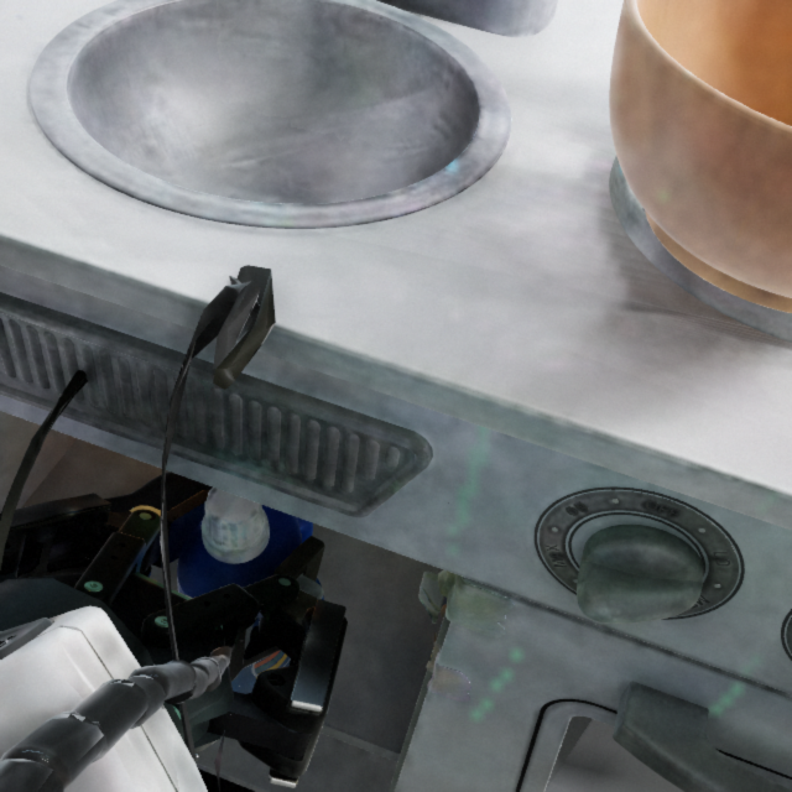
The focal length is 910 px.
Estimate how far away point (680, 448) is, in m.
0.228
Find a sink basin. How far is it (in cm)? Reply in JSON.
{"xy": [215, 136], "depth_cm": 37.7}
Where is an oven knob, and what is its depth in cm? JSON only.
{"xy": [625, 584], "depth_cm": 25.4}
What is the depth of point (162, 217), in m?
0.266
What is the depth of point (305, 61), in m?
0.384
